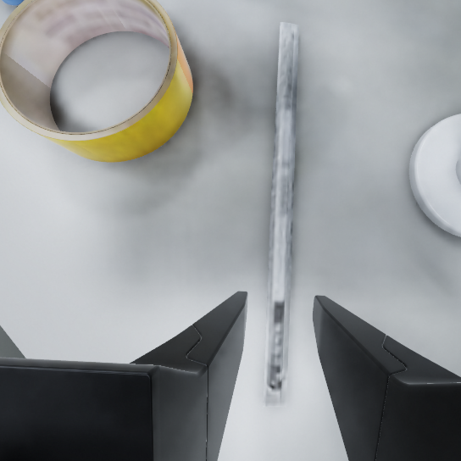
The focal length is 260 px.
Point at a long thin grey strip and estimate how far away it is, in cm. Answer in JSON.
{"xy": [277, 361], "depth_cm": 12.7}
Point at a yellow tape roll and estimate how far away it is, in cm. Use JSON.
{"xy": [68, 12], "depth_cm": 13.8}
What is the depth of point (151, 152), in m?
0.147
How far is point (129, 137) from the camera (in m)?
0.126
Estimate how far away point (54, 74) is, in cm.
15.3
